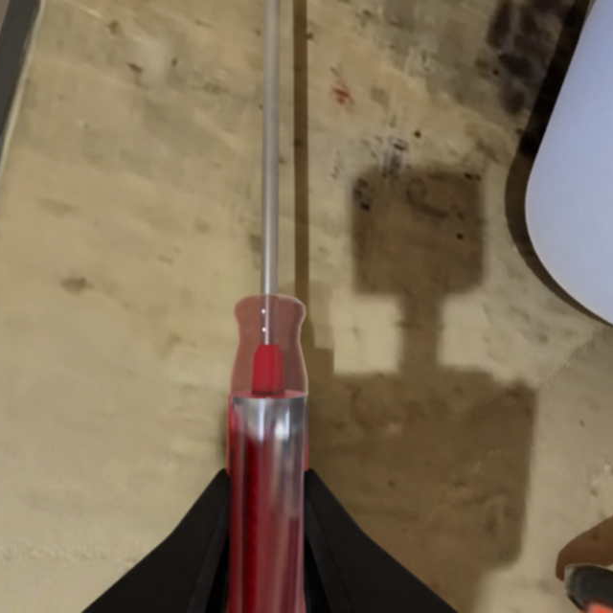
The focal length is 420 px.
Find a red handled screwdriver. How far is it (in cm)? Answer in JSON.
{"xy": [275, 331], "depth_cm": 9.9}
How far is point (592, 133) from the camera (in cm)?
10.1
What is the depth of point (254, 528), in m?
0.09
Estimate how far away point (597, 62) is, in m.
0.11
